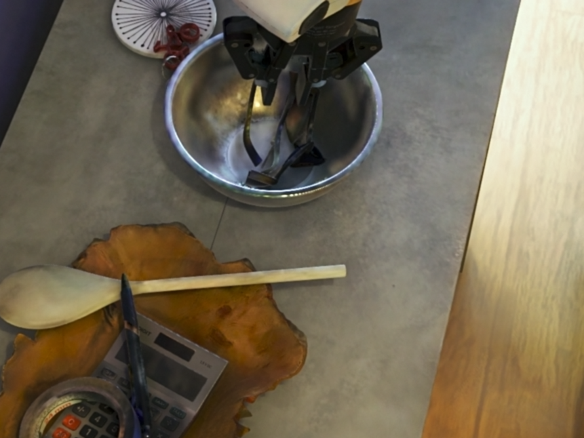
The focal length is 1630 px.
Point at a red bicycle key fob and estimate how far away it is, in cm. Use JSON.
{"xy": [181, 32], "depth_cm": 159.4}
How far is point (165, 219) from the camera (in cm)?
149.5
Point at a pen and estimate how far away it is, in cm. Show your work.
Pixel: (140, 402)
Edge pixels: (124, 273), (145, 437)
Size in pixels = √((145 - 124)² + (437 - 273)²) = 165 px
Actual size ≈ 14.3 cm
Distance from the camera = focal length · actual size / size in pixels = 1630 · 14.3 / 165 = 141.3 cm
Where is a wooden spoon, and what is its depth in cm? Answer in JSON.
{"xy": [31, 290], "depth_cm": 139.4}
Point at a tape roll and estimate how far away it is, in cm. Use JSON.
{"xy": [91, 387], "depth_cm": 133.5}
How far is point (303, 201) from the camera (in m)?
1.452
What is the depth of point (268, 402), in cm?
139.2
